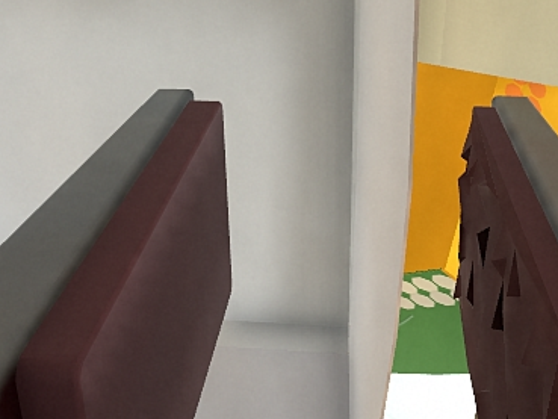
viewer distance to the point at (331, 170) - 16.6 centimeters
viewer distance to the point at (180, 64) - 15.8 centimeters
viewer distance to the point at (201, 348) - 7.0 centimeters
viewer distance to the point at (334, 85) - 15.4 centimeters
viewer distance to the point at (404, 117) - 10.1 centimeters
